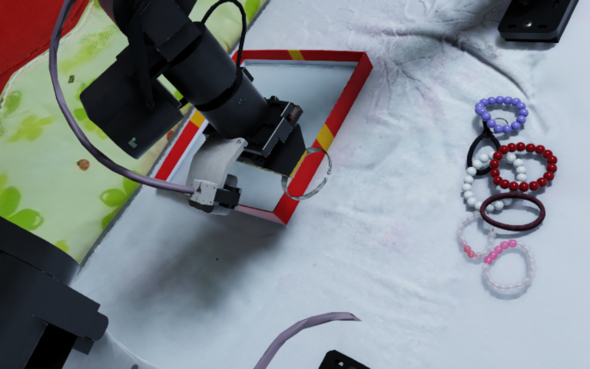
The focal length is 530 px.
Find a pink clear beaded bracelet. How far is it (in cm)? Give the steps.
Location: (525, 250)
Opposite edges: (484, 270), (535, 261)
Size in pixels = sqrt((535 - 484)**2 + (270 - 261)**2) = 52 px
Real size ~ 4.6 cm
Distance = focal length * real size / size in pixels = 530 * 4.6 / 52 = 46.9 cm
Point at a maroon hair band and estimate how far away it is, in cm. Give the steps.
Location: (535, 222)
Opposite edges: (512, 192), (512, 231)
Size in pixels = 231 - 192 = 39 px
Real size ~ 4.0 cm
Distance = focal length * real size / size in pixels = 530 * 4.0 / 39 = 54.4 cm
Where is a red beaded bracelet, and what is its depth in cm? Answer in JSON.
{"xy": [495, 173], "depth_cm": 53.8}
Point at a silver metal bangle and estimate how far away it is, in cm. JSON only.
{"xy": [285, 181], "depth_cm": 58.9}
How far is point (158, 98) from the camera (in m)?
0.45
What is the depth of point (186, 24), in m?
0.41
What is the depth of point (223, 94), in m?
0.48
